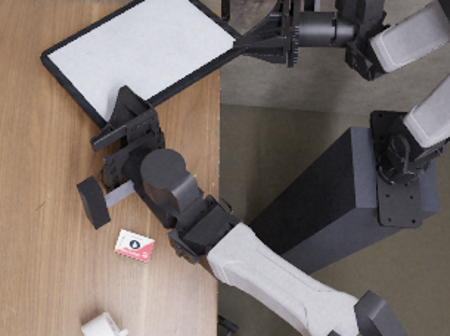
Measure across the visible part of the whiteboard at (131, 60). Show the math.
Real size ≈ 28.0 cm
Edges: (69, 95), (215, 14)
Size in pixels = √((215 − 69)² + (95 − 14)²) = 167 px
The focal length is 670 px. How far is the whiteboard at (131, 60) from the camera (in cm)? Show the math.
Distance = focal length × real size / size in pixels = 670 × 28.0 / 167 = 112.3 cm
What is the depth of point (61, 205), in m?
1.04
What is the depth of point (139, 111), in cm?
93.9
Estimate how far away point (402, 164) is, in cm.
100.5
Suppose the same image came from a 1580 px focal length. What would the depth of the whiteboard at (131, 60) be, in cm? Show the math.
Distance = focal length × real size / size in pixels = 1580 × 28.0 / 167 = 264.9 cm
